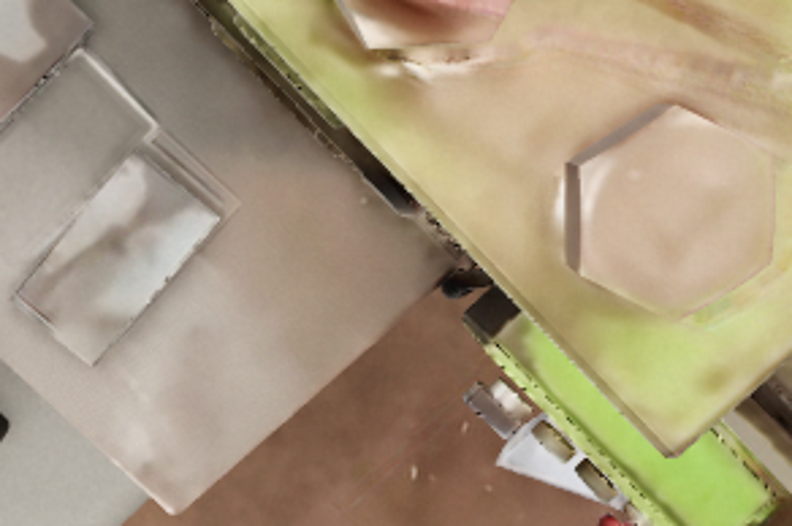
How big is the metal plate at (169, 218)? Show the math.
Actual size ≈ 11.4 cm
Opposite edges: (50, 333), (176, 181)
Size in the image = √((176 − 50)² + (333 − 181)²) = 197 px
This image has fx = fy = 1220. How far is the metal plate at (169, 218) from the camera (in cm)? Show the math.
Depth = focal length × actual size ÷ size in the image = 1220 × 11.4 ÷ 197 = 70.6 cm
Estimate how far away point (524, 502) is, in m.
1.447
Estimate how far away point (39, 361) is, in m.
0.710
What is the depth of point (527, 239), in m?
0.242
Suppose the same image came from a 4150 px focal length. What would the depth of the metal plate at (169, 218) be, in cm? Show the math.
Depth = focal length × actual size ÷ size in the image = 4150 × 11.4 ÷ 197 = 240.2 cm
